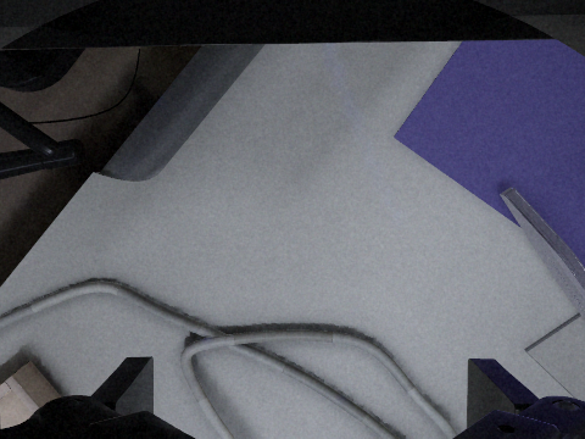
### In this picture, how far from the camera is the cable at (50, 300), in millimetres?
437 mm

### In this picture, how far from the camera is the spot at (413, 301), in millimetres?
435 mm

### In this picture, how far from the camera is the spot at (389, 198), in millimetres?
430 mm

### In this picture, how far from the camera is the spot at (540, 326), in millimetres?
432 mm

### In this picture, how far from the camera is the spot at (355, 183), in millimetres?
431 mm

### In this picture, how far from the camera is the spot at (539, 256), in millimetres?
429 mm

